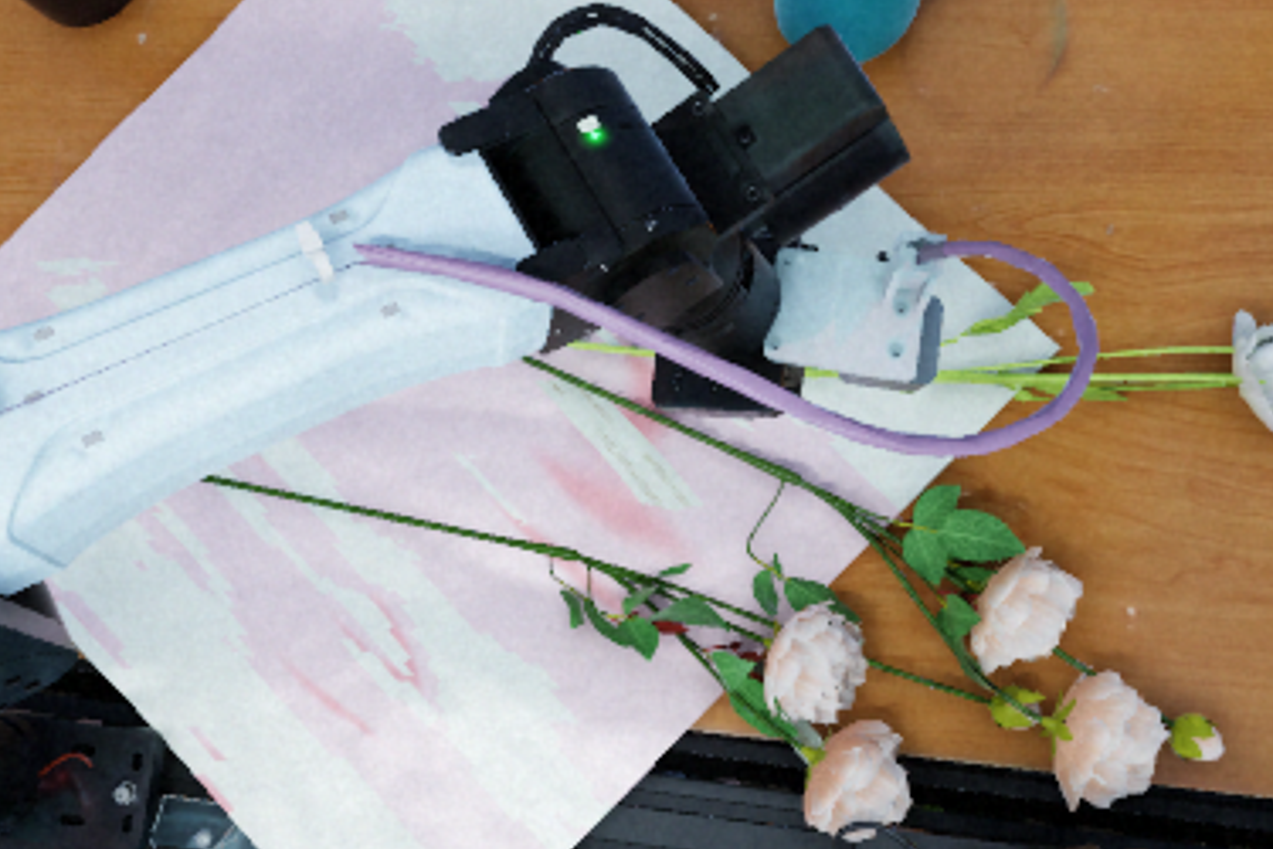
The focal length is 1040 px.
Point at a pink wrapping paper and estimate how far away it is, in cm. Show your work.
Pixel: (473, 731)
Opposite edges: (216, 797), (510, 546)
Size in the image = √((510 - 216)² + (797 - 546)²) = 387 px
Actual size ≈ 22.8 cm
Distance = focal length × actual size / size in the image = 1040 × 22.8 / 387 = 61.3 cm
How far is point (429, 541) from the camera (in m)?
0.632
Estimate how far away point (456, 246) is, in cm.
30.6
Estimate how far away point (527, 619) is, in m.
0.615
